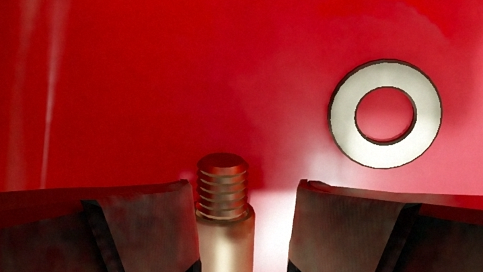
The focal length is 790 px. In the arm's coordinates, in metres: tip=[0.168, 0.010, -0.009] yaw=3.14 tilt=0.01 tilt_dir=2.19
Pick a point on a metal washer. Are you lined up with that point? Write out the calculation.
Metal washer: pixel (421, 93)
Spot straight below the gripper: (238, 199)
Error right in the picture: about 0.026 m
Error up in the picture: about 0.013 m
Picture right, in the arm's axes = (cos(yaw), sin(yaw)) = (cos(3.14), sin(3.14)) = (-1.000, 0.002)
Picture up, in the arm's axes = (-sin(yaw), cos(yaw)) = (-0.002, -1.000)
Move = error right * picture right + error up * picture up = 0.026 * (-1.000, 0.002) + 0.013 * (-0.002, -1.000) = (-0.026, -0.013) m
Goal = tip + move = (0.168, 0.010) + (-0.026, -0.013) = (0.142, -0.003) m
Length of the move = sqrt((-0.026)^2 + (-0.013)^2) = 0.029 m
Lined up (within 0.02 m)? 0.029 >= 0.02, so no
